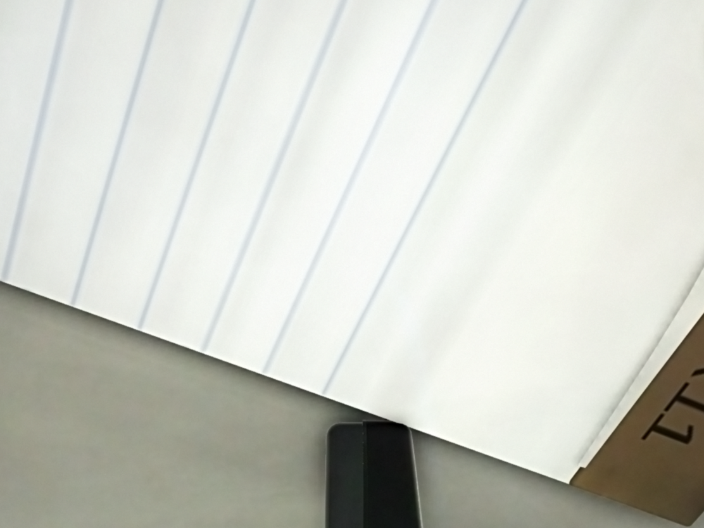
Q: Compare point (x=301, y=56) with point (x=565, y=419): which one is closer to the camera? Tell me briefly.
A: Closer: point (x=301, y=56)
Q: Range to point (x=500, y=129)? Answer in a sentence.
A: It's about 0.067m away.
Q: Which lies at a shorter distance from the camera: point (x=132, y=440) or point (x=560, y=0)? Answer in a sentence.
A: The nearer one is point (x=560, y=0).
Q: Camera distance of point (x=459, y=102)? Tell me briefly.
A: Depth: 0.066m.
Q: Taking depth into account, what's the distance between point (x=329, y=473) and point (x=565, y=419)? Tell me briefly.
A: Close to 0.034m.
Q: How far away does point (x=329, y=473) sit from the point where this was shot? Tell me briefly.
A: Depth: 0.076m.
